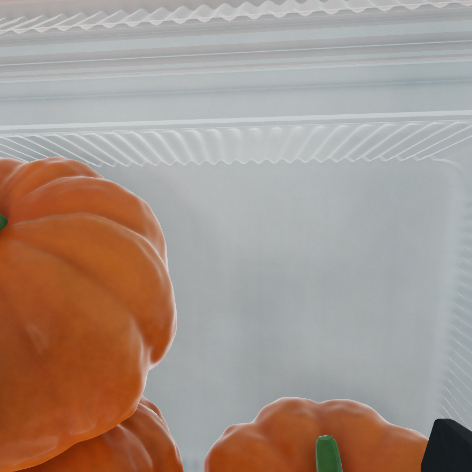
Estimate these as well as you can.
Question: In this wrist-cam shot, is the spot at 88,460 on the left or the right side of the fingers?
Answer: Left

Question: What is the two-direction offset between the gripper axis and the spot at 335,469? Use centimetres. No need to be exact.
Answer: 4 cm right, 3 cm down

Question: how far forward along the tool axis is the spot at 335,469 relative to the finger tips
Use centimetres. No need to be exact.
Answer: 2 cm

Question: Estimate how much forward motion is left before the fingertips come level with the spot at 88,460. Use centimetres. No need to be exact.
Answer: 3 cm

